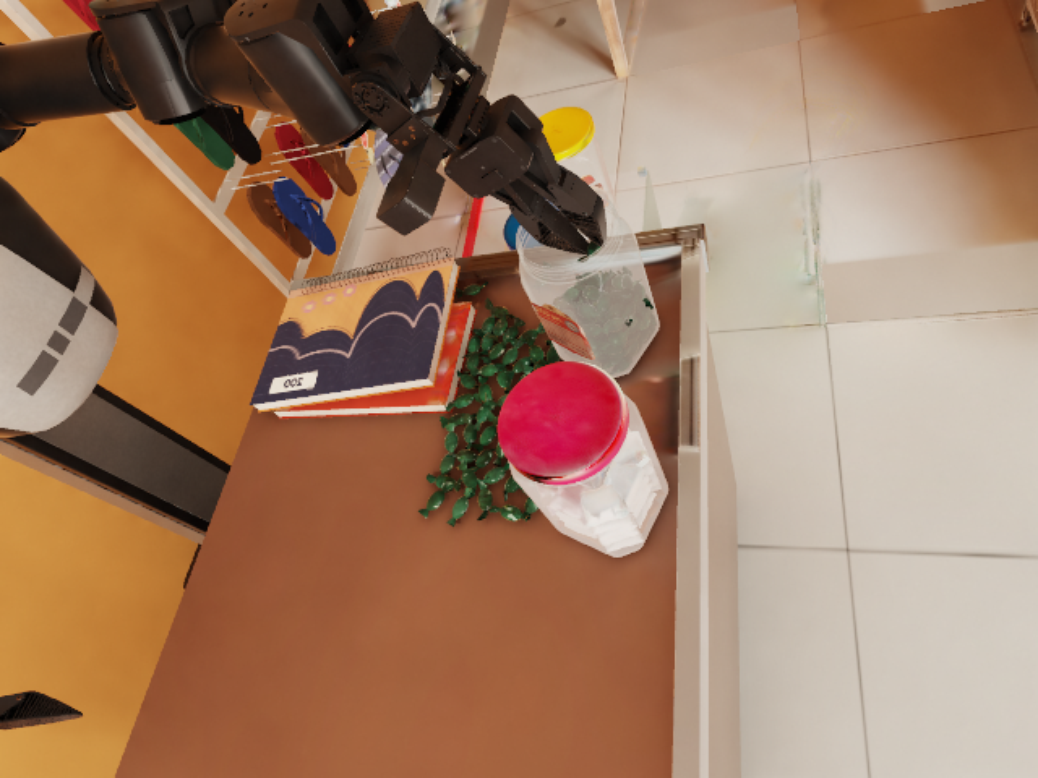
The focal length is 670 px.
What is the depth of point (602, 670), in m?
0.65
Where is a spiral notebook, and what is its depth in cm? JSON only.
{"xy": [386, 342], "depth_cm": 90.9}
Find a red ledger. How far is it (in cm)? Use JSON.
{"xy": [466, 310], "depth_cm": 92.1}
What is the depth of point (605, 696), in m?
0.64
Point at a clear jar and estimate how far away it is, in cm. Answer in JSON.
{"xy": [618, 530], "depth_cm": 63.2}
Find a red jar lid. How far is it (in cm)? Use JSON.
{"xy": [540, 443], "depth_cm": 56.4}
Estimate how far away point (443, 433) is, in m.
0.85
